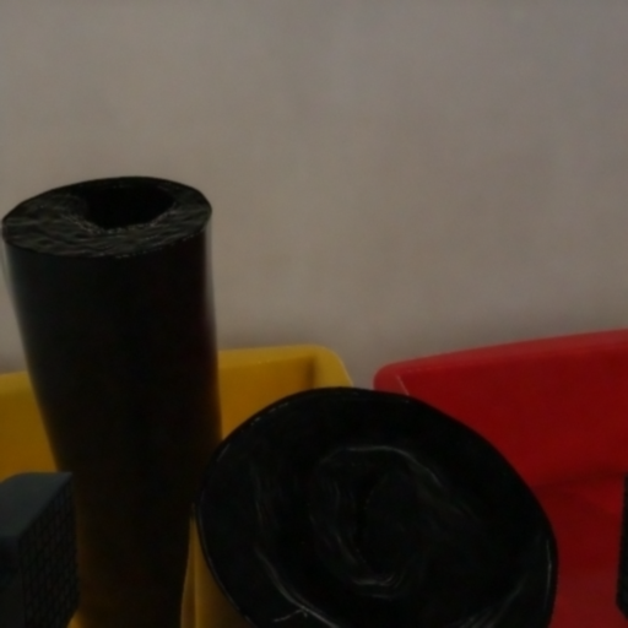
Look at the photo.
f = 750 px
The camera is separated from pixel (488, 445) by 0.10 m.
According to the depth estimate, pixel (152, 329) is 0.16 m from the camera.
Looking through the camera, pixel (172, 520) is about 0.19 m away.
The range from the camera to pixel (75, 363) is 0.16 m.
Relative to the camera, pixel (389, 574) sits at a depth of 0.08 m.
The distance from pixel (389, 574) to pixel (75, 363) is 0.10 m.
